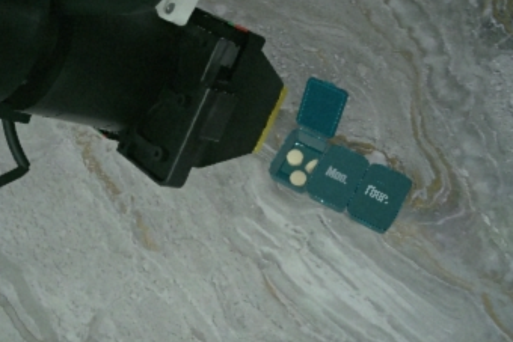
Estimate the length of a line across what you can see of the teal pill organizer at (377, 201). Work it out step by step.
Physical size: about 8.4 cm
Edges: (294, 128), (411, 186)
Size in the image = sqrt((411 - 294)^2 + (186 - 128)^2) = 131 px
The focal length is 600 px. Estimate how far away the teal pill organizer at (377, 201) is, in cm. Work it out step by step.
Distance from the camera = focal length * physical size / size in the image = 600 * 8.4 / 131 = 38.5 cm
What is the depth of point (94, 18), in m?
0.207
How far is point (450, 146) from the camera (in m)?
0.412
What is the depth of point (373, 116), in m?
0.432
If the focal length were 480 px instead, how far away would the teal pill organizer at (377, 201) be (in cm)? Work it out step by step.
Distance from the camera = focal length * physical size / size in the image = 480 * 8.4 / 131 = 30.8 cm
